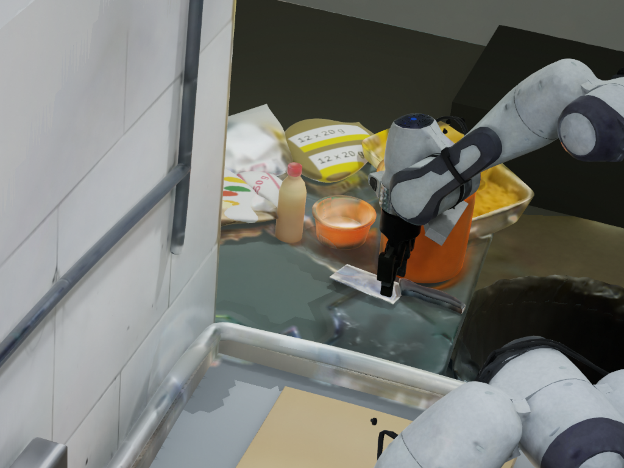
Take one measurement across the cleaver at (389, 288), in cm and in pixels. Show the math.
Actual span ≈ 26.4 cm
Opposite edges: (332, 275), (465, 307)
Span in pixels = √((465 - 332)² + (307 - 275)²) = 137 px
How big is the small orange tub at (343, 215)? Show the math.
Actual span ≈ 11.5 cm
Opposite edges: (315, 222), (374, 222)
Span in pixels = 374 - 315 = 59 px
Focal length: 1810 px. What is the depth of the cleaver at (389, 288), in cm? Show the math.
Distance = focal length · actual span / span in pixels = 1810 · 26.4 / 137 = 348.8 cm
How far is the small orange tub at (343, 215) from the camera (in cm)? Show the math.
Distance = focal length · actual span / span in pixels = 1810 · 11.5 / 59 = 352.8 cm
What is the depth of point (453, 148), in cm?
297.5
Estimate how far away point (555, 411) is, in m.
2.01
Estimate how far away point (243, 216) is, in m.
3.54
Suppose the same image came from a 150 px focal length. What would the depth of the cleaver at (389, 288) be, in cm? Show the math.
Distance = focal length · actual span / span in pixels = 150 · 26.4 / 137 = 28.9 cm
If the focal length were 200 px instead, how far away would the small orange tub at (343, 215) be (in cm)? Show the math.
Distance = focal length · actual span / span in pixels = 200 · 11.5 / 59 = 39.0 cm
